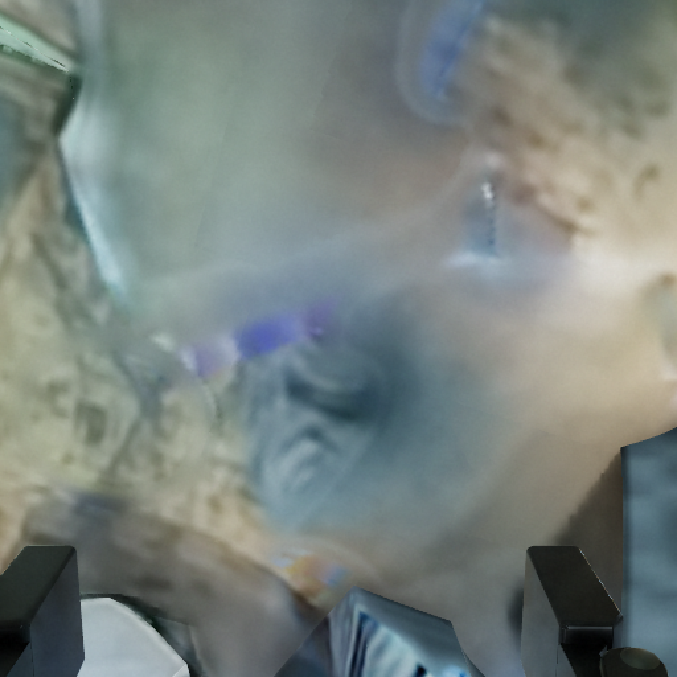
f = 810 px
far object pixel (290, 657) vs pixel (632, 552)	Pixel (290, 657).
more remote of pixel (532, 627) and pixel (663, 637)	Pixel (663, 637).
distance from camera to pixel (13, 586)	102 millimeters.
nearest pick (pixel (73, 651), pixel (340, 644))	Pixel (73, 651).
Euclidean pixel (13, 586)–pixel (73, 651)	15 millimeters.
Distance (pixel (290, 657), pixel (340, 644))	32 millimeters.
